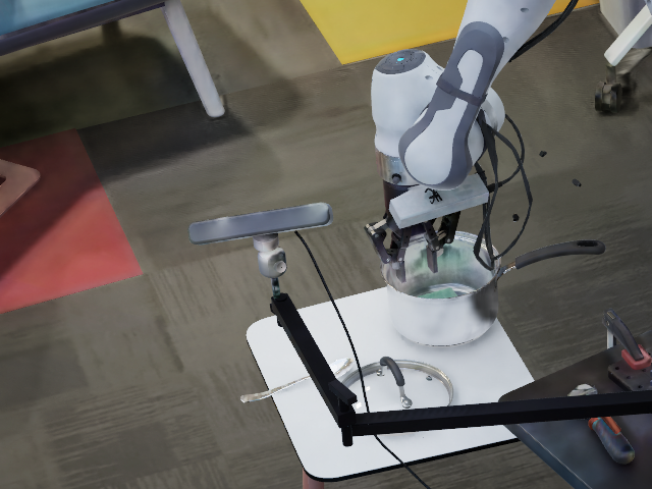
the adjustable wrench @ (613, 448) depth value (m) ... 3.21
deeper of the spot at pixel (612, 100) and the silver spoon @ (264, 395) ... spot at pixel (612, 100)
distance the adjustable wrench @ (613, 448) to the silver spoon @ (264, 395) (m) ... 0.61
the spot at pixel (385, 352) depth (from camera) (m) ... 3.68
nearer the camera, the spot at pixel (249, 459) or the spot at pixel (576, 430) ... spot at pixel (576, 430)
